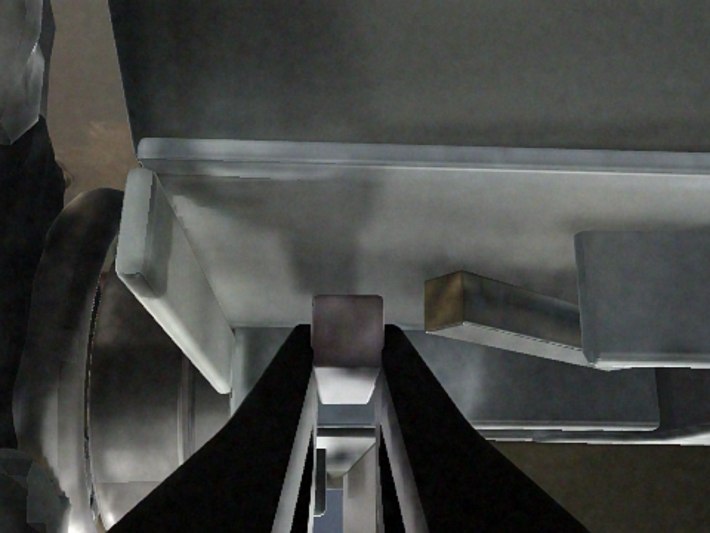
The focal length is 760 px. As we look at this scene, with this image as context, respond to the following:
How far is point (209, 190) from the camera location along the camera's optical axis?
0.104 m

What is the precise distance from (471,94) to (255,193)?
3.2 cm

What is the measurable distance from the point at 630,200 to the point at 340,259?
4.9 centimetres

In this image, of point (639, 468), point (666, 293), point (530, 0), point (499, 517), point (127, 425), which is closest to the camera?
point (499, 517)

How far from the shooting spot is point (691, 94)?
9.6cm

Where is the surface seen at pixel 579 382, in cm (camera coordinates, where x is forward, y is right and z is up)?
(18.3, 5.4, -2.8)

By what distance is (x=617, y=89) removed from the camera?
0.313 feet

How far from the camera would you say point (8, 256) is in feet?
0.735

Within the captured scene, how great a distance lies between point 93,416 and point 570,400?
142mm

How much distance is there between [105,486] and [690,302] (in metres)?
0.190

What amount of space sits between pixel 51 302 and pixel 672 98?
184mm

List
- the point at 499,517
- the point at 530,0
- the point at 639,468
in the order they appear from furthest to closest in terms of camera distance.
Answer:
the point at 639,468
the point at 530,0
the point at 499,517

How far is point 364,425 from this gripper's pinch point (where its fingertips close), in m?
0.067

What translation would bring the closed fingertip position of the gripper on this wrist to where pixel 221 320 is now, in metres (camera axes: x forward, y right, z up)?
(0.040, -0.026, 0.002)

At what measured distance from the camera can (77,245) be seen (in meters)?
0.236

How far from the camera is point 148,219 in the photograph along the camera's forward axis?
9.1 centimetres

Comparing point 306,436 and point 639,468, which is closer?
point 306,436

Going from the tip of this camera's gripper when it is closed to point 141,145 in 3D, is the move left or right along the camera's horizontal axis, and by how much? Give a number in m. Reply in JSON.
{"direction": "left", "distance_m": 0.026}

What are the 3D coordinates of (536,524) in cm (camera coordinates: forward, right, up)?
(6.2, 1.5, -2.1)

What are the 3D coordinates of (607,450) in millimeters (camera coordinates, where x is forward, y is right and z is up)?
(189, 63, -46)

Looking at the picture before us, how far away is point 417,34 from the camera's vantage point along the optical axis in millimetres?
90

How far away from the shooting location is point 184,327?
0.382 ft

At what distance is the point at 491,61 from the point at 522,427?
0.361 feet

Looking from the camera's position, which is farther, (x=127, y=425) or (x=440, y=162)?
(x=127, y=425)

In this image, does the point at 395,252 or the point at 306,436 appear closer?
the point at 306,436

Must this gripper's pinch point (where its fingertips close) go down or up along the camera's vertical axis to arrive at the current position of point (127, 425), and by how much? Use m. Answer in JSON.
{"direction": "down", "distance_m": 0.036}

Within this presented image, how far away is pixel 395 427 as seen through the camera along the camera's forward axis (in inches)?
3.27
